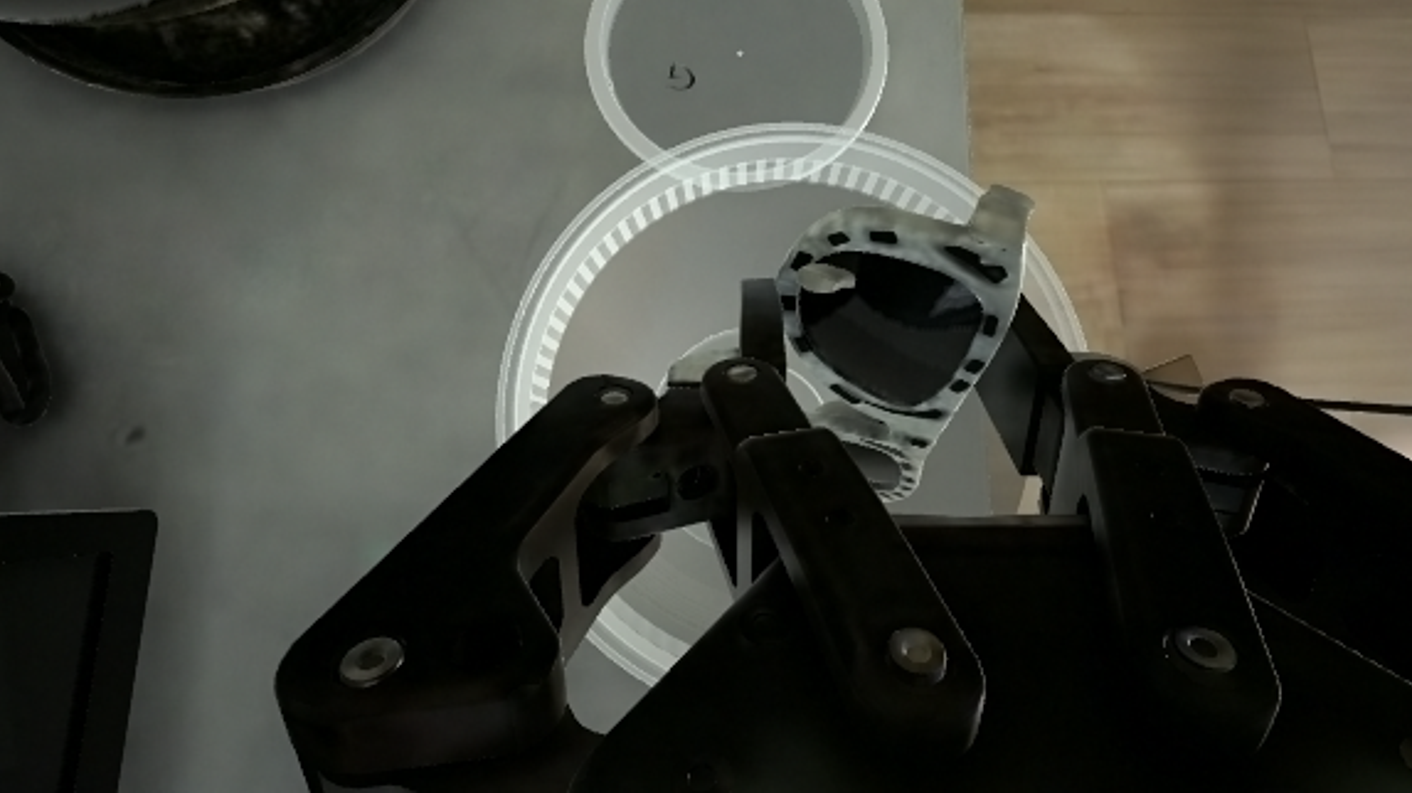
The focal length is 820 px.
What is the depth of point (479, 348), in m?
0.291
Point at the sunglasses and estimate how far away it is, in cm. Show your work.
Pixel: (888, 269)
Endpoints: (789, 251), (986, 366)
Span in the image = √((986 − 789)² + (366 − 251)²) = 228 px
Actual span ≈ 4.3 cm
Distance from the camera = focal length × actual span / span in the image = 820 × 4.3 / 228 = 15.5 cm
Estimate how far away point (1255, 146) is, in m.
1.028
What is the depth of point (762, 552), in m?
0.101
